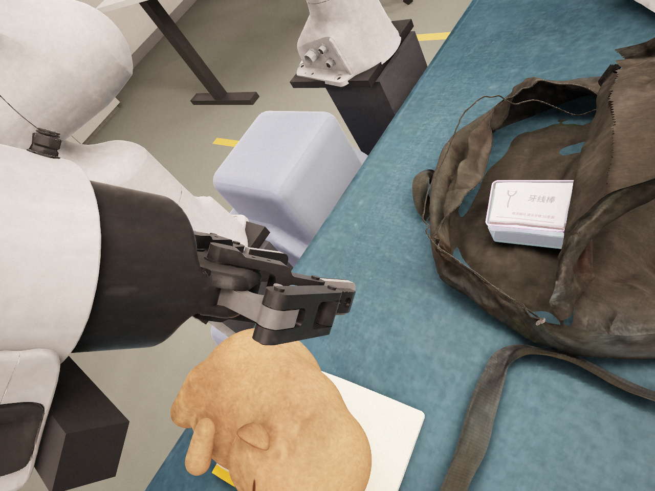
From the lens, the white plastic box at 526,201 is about 19.7 inches away.
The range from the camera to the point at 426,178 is 23.5 inches.
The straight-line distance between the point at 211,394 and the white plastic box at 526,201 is 14.6 inches.
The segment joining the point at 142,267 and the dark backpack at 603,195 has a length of 13.9 inches.
